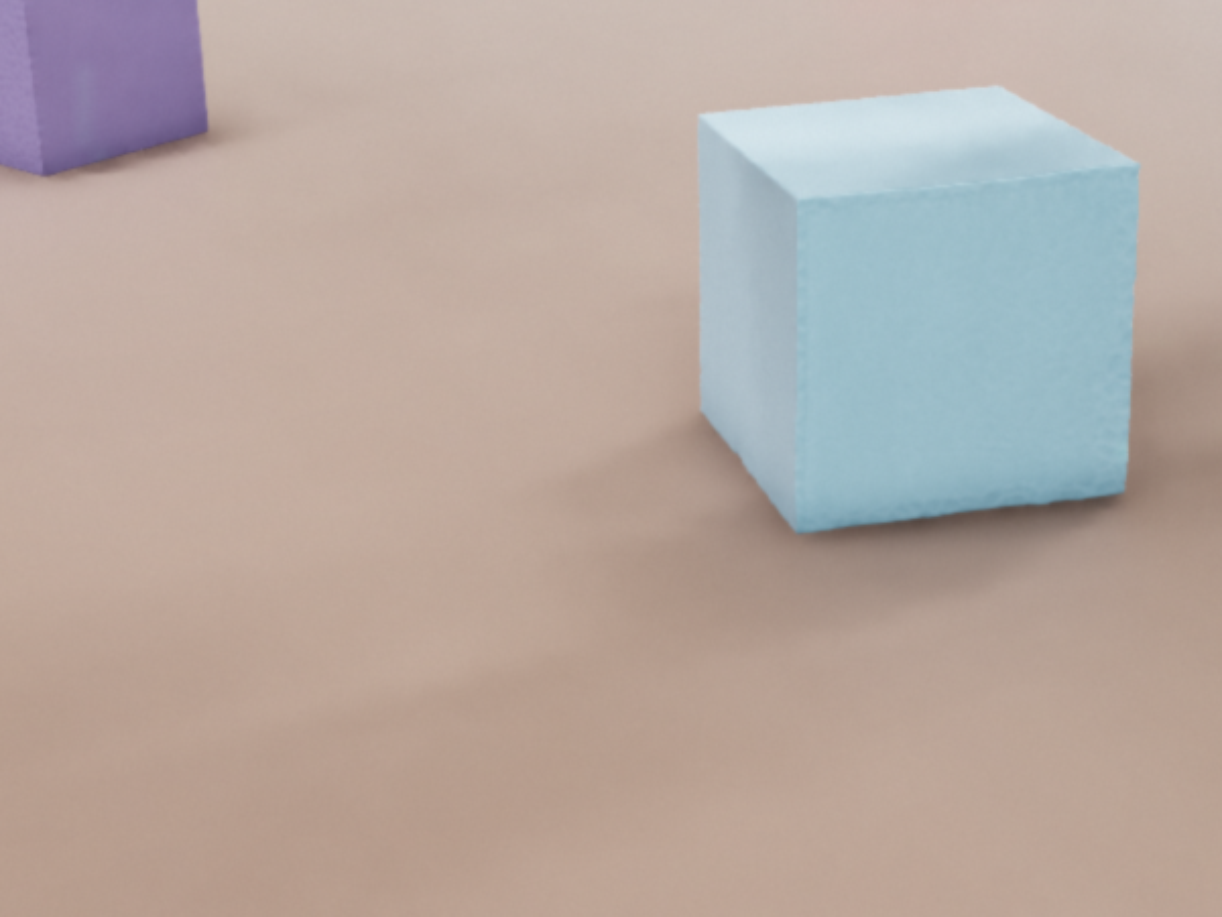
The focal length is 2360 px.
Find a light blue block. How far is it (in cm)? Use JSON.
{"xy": [918, 346], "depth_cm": 39.5}
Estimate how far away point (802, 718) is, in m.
0.344
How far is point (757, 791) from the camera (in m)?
0.325
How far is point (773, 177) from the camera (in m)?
0.396
